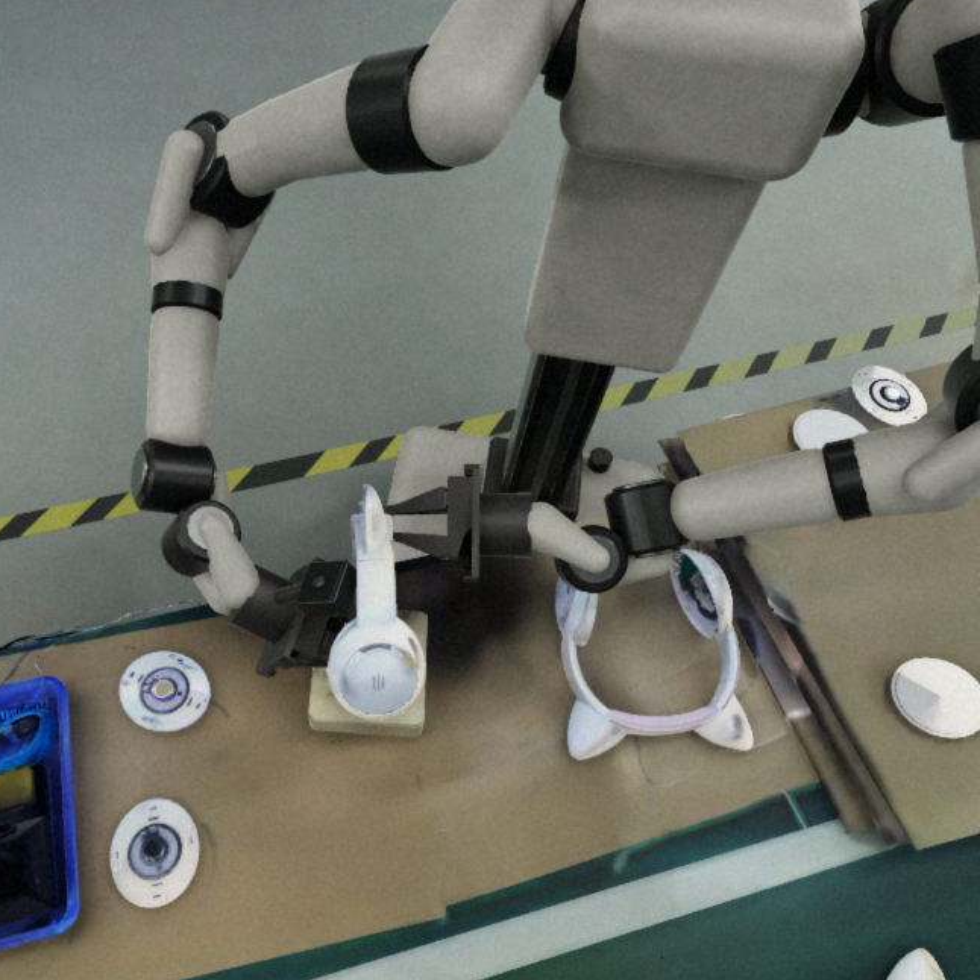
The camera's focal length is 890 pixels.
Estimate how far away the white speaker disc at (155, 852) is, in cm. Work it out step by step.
Real span ~ 7.6 cm
Opposite edges: (111, 852), (198, 852)
Span in pixels = 198 - 111 = 87 px
Distance from the camera = focal length * real span / span in pixels = 890 * 7.6 / 87 = 77.7 cm
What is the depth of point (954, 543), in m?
0.929
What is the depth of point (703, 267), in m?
0.821
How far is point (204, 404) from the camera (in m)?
0.792
